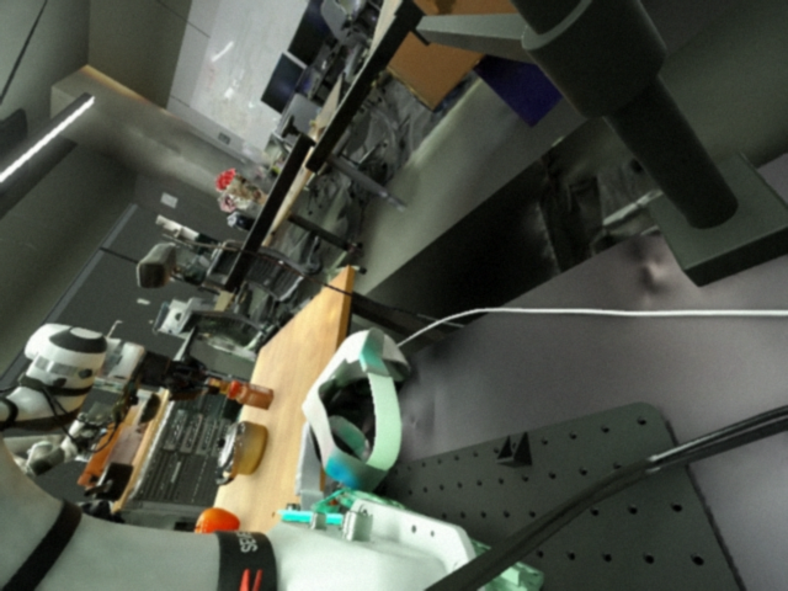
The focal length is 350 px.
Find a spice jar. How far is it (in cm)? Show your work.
Pixel: (261, 393)
Edges: (238, 391), (271, 400)
Span in pixels = √((271 − 238)² + (400 − 391)²) = 34 px
Actual span ≈ 8.4 cm
Distance from the camera = focal length × actual span ÷ span in pixels = 350 × 8.4 ÷ 34 = 86.5 cm
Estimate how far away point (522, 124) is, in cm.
187.0
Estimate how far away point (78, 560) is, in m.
0.20
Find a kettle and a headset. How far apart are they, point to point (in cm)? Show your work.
Kettle: at (246, 462), depth ≈ 78.2 cm
Headset: at (341, 394), depth ≈ 48.8 cm
Offset across the image ≈ 34.5 cm
Depth offset = 78.2 − 48.8 = 29.4 cm
Straight-line distance = √(offset across the image² + depth offset²) = √(34.5² + 29.4²) = 45.3 cm
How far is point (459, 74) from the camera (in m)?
1.54
